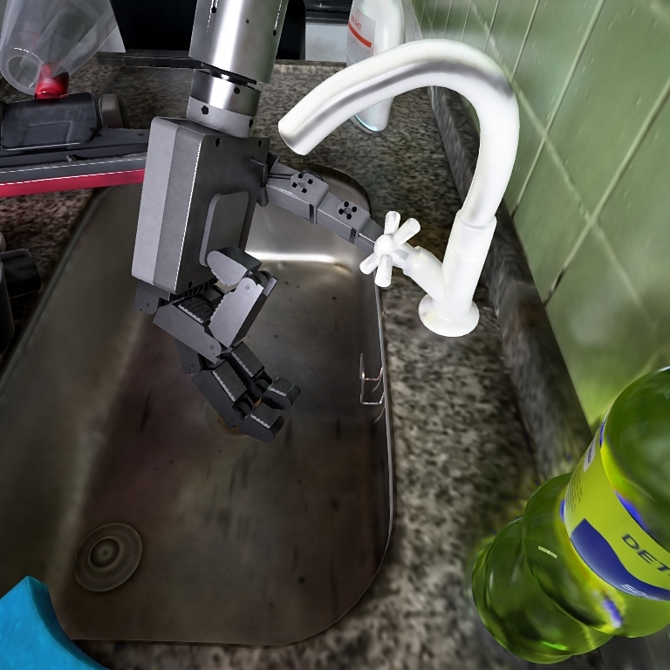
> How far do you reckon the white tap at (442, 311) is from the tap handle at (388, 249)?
70 mm
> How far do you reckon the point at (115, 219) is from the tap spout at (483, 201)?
408 mm
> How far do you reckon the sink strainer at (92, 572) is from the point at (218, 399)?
182 mm
